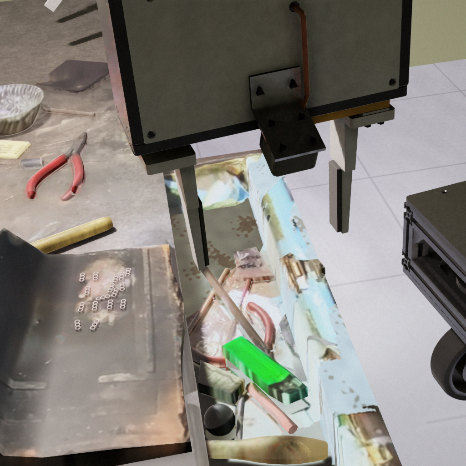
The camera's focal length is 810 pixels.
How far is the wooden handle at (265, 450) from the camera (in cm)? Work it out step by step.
Physical span ≈ 1.9 cm
Opposite edges: (265, 463), (266, 435)
Span in pixels = sqrt((266 - 265)^2 + (463 - 435)^2) = 28 px
Distance from the camera = focal length * physical span / span in pixels = 810 * 1.9 / 28 = 55.0 cm
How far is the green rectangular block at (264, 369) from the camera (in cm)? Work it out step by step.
Physical span ≈ 2.4 cm
Opposite edges: (255, 383), (273, 359)
Span in pixels = sqrt((273 - 255)^2 + (383 - 359)^2) = 30 px
Distance from the camera = focal length * physical span / span in pixels = 810 * 2.4 / 30 = 64.8 cm
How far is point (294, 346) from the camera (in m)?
0.68
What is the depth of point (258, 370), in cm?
63.6
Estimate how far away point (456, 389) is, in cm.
133.1
